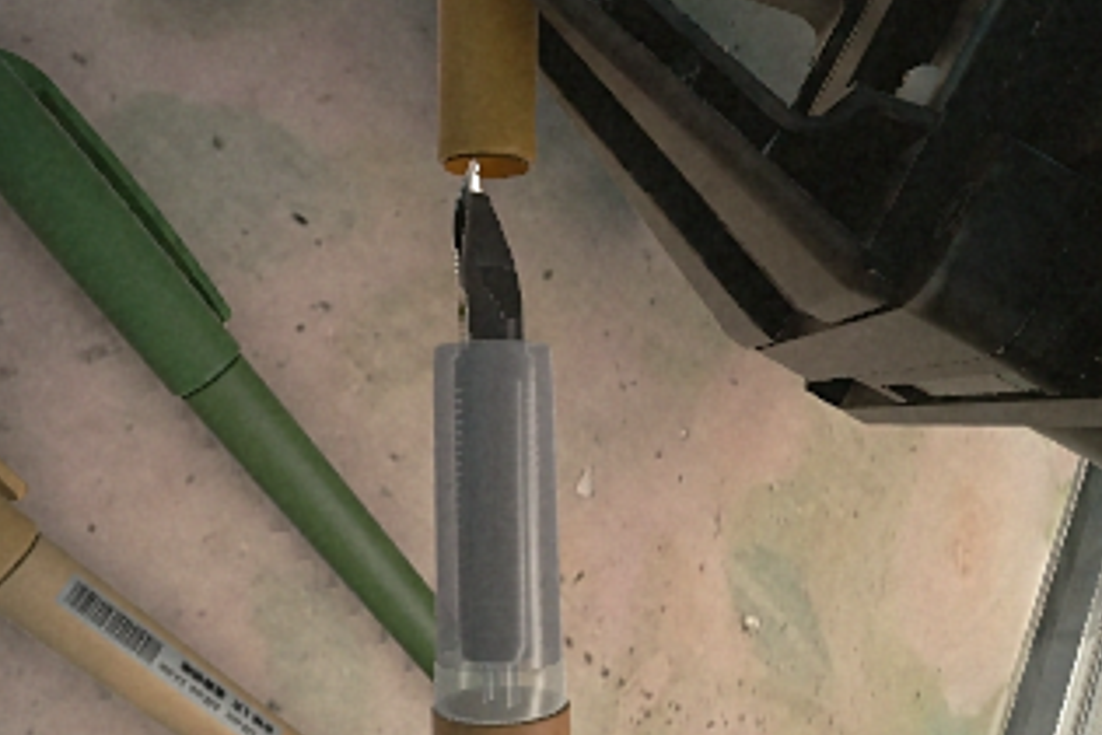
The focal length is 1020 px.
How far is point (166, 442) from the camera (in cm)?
16.4
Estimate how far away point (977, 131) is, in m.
0.106
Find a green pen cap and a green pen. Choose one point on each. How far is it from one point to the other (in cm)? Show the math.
Green pen cap: pixel (176, 334), depth: about 15.4 cm
Green pen: pixel (295, 488), depth: about 16.7 cm
Difference across the image: about 2.9 cm
Depth difference = 16.7 - 15.4 = 1.3 cm
Distance = sqrt(difference across the image^2 + depth difference^2) = sqrt(2.9^2 + 1.3^2) = 3.2 cm
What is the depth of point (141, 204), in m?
0.158
